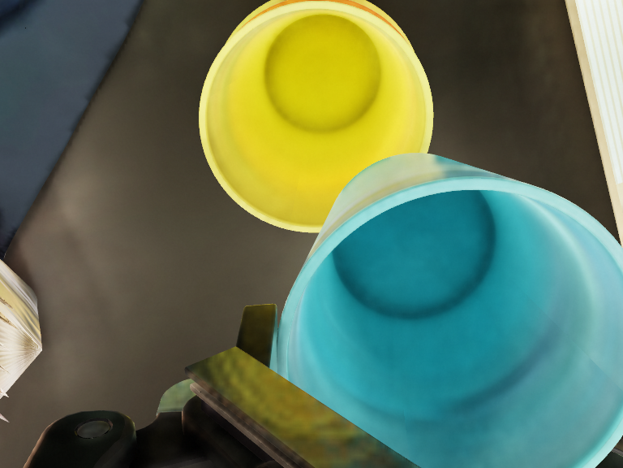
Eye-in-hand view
how far away is the spot at pixel (265, 404) from the camera in this shot
Answer:
10.0 centimeters
Would you say the yellow cup at (331, 77) is behind the spot at pixel (121, 465), depth-wise, from the camera's view?
Answer:
Yes
The spot at pixel (204, 24) vs the spot at pixel (451, 409): how much deeper into the scene is the first?
Answer:
15.5 centimeters
Would you say the spot at pixel (160, 342) is behind the spot at pixel (479, 67), depth-wise, from the camera's view?
Answer:
Yes
Measure the straight-line distance from the spot at pixel (121, 465) to the yellow cup at (331, 77).
Answer:
23.9 centimeters
